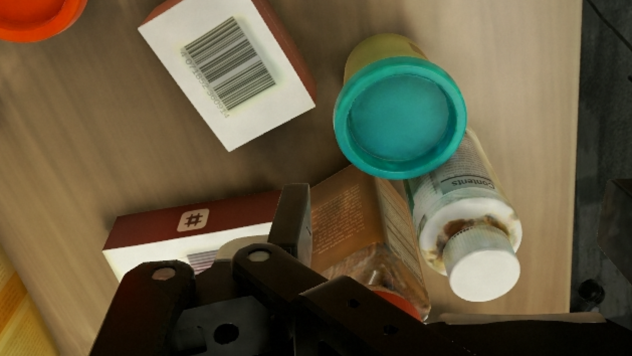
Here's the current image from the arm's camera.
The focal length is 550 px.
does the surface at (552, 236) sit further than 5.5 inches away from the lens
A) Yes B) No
A
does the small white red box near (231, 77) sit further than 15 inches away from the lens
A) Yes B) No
B
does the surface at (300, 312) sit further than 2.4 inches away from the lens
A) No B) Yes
B
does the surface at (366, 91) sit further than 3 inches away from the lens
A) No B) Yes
B
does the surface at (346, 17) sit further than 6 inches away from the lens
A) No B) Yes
B
